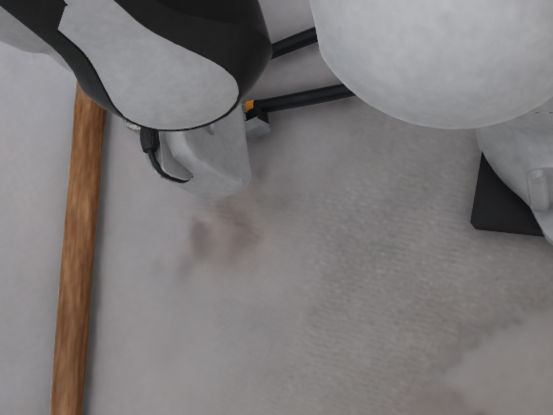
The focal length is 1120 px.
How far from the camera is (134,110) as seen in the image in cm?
57.1

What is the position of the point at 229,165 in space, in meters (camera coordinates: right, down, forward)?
(-0.031, -0.028, 0.738)

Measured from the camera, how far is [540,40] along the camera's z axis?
0.37m

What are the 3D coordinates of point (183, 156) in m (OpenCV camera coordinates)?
(-0.059, -0.032, 0.710)

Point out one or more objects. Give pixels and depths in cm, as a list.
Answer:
- brown wooden pole (78, 264): 83.0 cm

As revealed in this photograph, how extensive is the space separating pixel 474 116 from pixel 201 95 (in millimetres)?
199

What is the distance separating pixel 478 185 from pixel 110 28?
1.007 ft

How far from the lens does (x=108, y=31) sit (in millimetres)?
522

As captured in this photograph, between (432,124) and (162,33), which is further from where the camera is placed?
(162,33)

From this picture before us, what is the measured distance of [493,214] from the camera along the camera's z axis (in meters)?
0.72

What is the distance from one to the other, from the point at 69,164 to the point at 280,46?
0.611 ft

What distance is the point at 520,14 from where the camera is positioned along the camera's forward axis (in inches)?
14.35

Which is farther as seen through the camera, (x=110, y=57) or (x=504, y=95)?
(x=110, y=57)

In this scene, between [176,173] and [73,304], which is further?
[73,304]

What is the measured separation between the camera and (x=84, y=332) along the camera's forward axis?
0.82m

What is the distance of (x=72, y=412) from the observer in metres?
0.80

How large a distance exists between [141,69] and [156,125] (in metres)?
0.05

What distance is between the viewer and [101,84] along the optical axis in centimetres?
55.7
